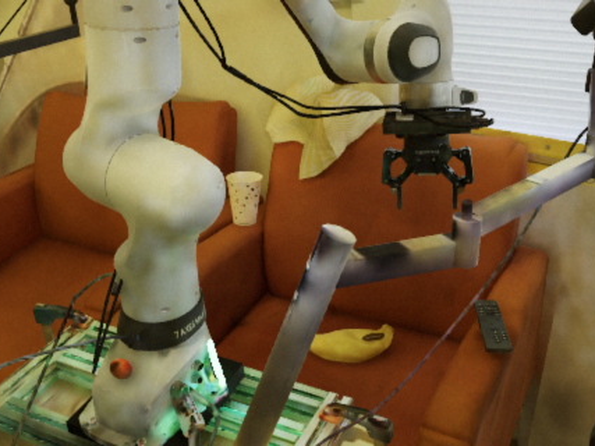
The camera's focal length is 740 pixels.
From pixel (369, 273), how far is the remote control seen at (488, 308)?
0.8 m
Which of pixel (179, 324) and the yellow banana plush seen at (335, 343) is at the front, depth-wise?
pixel (179, 324)
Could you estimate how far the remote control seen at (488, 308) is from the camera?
1.4 m
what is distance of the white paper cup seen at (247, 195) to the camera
1.8 m
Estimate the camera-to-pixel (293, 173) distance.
1.8 m
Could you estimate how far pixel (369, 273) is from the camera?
0.7 m
